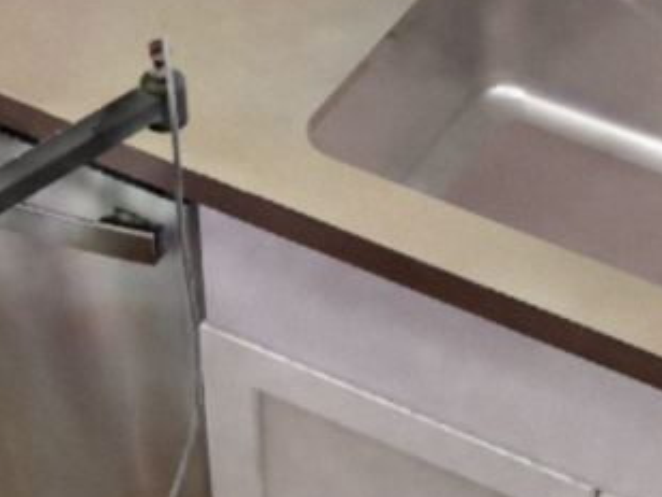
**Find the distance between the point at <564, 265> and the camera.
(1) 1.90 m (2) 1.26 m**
1

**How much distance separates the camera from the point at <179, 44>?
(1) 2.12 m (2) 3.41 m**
1

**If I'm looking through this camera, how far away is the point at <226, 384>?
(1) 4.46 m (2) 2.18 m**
2

